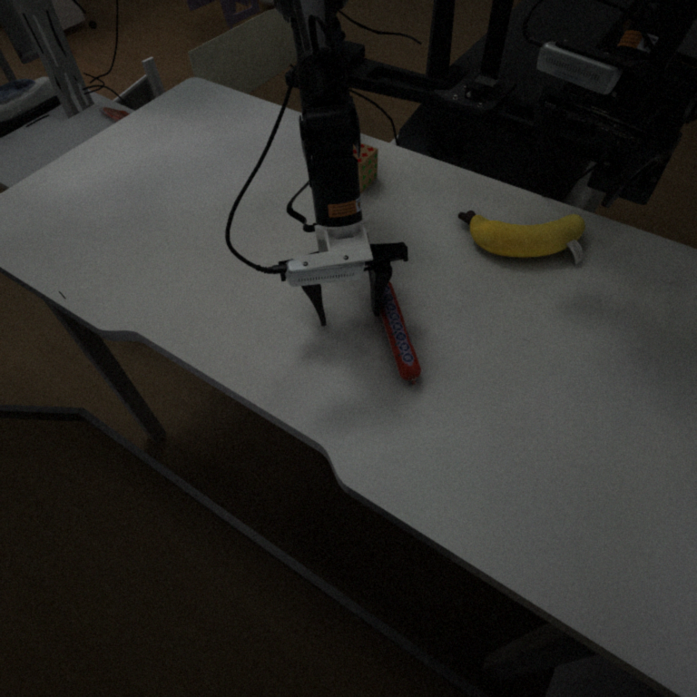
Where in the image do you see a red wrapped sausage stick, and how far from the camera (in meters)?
[401,333], 0.657 meters

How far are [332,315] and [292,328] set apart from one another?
59 millimetres

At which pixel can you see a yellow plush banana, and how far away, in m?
[530, 240], 0.736 m

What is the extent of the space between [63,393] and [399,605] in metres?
1.135

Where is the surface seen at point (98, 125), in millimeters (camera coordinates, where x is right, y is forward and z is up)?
(-862, 1758, 769)

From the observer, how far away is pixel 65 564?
49.00 inches

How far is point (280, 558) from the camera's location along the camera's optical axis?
3.914 feet

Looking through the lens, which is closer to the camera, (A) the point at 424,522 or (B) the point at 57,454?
(A) the point at 424,522

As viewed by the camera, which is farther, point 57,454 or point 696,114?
point 57,454

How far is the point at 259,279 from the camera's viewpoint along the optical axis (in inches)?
29.88

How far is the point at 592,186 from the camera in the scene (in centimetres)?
81.1

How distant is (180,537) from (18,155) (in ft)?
4.398

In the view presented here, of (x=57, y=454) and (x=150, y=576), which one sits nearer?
(x=150, y=576)

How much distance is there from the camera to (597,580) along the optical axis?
505mm

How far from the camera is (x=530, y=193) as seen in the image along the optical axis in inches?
33.86

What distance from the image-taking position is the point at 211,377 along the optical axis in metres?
0.659

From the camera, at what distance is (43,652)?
3.726ft

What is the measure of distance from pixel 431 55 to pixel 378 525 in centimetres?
105.3

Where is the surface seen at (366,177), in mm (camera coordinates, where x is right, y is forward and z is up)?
(30, 858, 288)
